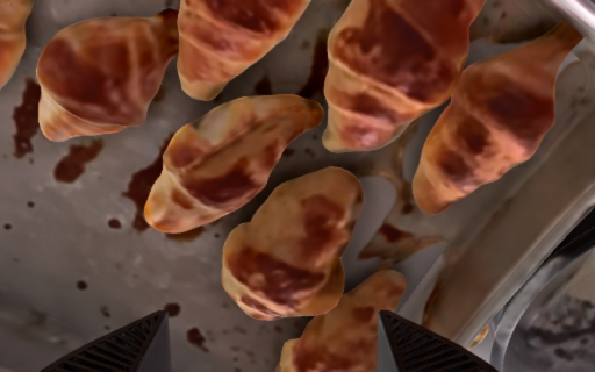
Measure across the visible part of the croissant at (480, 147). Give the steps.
Real span ≈ 8.5 cm
Edges: (448, 208), (541, 36)
Span in pixels = √((541 − 448)² + (208 − 36)²) = 196 px
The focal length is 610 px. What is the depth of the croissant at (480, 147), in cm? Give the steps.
Distance = focal length × real span / span in pixels = 610 × 8.5 / 196 = 26.5 cm
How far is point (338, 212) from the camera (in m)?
0.281
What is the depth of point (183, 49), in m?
0.249
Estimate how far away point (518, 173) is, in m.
0.299
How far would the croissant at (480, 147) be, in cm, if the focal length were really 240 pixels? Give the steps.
Distance = focal length × real span / span in pixels = 240 × 8.5 / 196 = 10.4 cm
